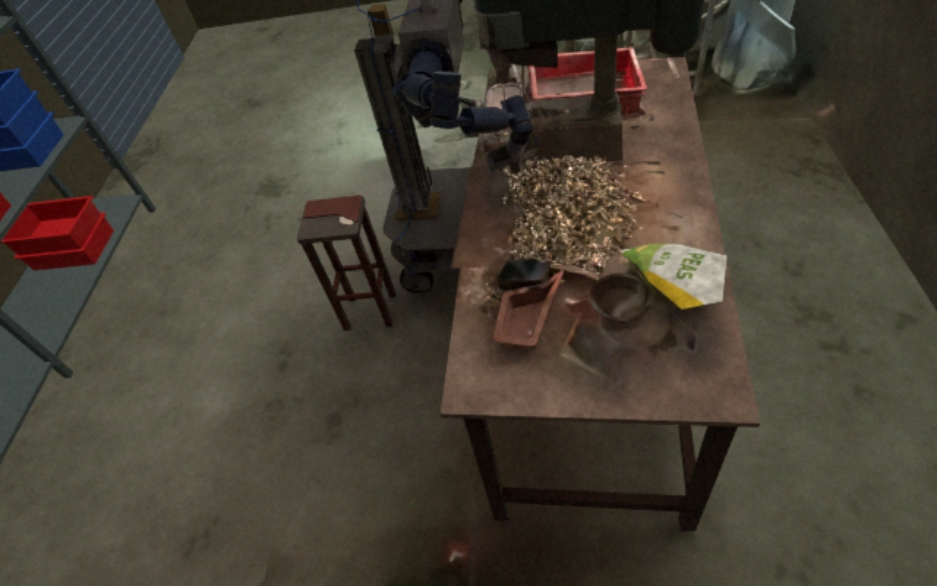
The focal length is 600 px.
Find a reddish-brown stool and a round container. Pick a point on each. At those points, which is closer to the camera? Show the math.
Reddish-brown stool: pixel (344, 224), depth ≈ 242.8 cm
Round container: pixel (617, 296), depth ≈ 168.6 cm
Compare the depths: 168.6 < 242.8
Answer: round container
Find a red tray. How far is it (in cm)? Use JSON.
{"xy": [513, 318], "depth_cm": 168.9}
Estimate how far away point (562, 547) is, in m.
2.103
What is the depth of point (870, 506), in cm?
204.6
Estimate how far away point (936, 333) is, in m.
2.429
